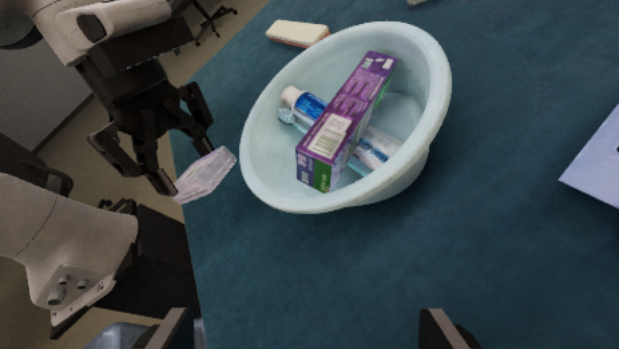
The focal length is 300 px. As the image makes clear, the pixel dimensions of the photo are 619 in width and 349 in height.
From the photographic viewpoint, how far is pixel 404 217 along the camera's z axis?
325 millimetres

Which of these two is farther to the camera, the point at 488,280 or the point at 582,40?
the point at 582,40

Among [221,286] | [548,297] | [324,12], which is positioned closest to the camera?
[548,297]

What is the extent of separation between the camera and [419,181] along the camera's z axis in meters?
0.334

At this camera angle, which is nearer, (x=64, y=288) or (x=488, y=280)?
(x=488, y=280)

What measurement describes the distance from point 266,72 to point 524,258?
54.3cm

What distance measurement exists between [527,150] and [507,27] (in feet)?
0.595

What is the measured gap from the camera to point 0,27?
0.263 meters

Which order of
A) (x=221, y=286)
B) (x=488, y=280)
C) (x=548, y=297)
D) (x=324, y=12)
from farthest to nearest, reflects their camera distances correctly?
(x=324, y=12), (x=221, y=286), (x=488, y=280), (x=548, y=297)

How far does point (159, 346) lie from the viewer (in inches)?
3.82

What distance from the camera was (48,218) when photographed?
47.4 cm

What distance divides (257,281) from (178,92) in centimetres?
25.0

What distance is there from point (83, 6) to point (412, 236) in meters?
0.373

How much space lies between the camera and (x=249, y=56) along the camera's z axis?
71.5 centimetres

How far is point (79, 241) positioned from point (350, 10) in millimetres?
644

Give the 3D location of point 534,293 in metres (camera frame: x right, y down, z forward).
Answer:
(0.170, 0.087, 0.245)

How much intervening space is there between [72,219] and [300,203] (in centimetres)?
44.5

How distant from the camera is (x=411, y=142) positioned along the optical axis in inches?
9.88

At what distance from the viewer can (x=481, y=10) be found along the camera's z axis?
39.8 cm

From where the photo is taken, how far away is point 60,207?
1.619ft

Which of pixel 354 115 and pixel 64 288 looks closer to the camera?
pixel 354 115

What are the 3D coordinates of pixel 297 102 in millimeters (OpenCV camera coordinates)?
(-16, -99, 386)

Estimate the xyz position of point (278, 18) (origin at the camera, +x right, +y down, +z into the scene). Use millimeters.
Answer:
(-80, -411, 737)
